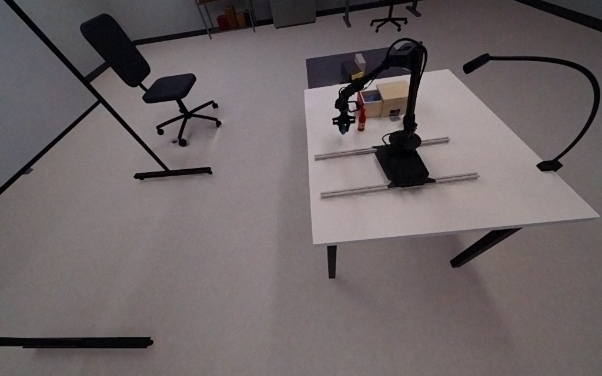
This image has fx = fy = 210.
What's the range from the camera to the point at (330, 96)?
123.5 cm
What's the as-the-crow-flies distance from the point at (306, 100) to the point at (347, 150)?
49.8 cm
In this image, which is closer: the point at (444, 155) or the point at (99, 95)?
the point at (444, 155)
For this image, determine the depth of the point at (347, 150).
94.0 cm
